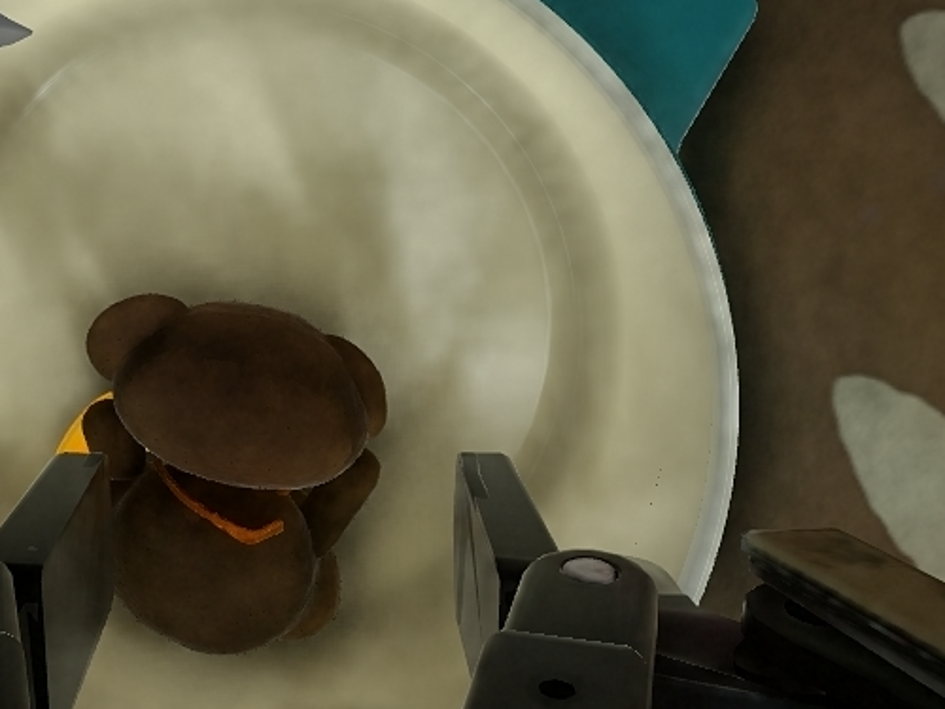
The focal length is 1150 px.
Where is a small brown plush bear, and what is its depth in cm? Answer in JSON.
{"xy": [242, 530], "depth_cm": 16.5}
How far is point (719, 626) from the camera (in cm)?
10.7
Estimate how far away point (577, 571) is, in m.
0.105
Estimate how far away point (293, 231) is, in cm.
19.1
